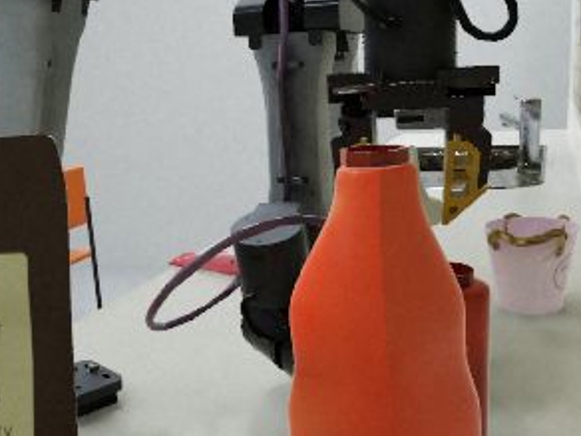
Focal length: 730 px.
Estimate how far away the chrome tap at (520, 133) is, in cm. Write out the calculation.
Actual size ≈ 18.8 cm
Opposite edges: (520, 96), (520, 172)
Size in the image = 172 − 96 = 76 px
Distance = focal length × actual size / size in the image = 730 × 18.8 / 76 = 180.6 cm
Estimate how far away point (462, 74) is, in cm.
42.3
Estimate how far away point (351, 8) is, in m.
0.616
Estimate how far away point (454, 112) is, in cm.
42.8
